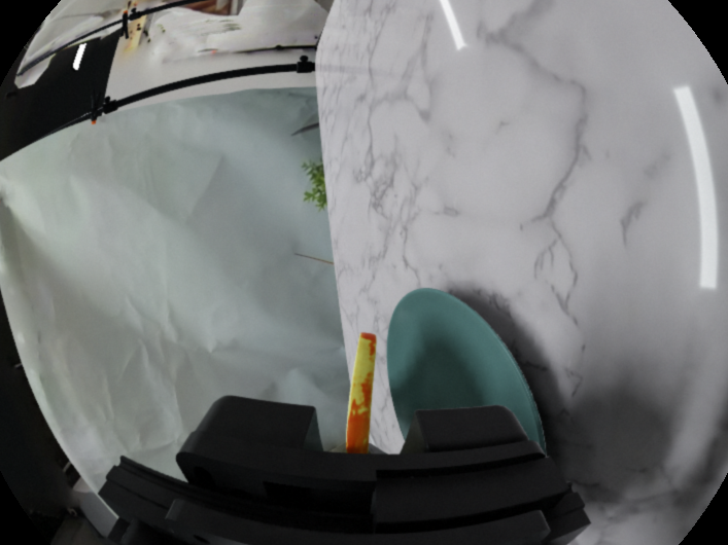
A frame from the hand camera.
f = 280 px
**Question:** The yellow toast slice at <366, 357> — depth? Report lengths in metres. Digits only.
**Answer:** 0.144

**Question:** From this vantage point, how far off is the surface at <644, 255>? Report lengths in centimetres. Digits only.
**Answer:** 6.1

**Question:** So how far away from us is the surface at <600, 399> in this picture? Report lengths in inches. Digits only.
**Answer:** 3.1

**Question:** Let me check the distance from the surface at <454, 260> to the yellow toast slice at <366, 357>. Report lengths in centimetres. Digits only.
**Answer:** 8.1

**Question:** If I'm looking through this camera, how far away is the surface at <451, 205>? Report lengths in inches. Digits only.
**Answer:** 6.5

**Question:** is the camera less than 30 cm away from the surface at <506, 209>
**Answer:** yes

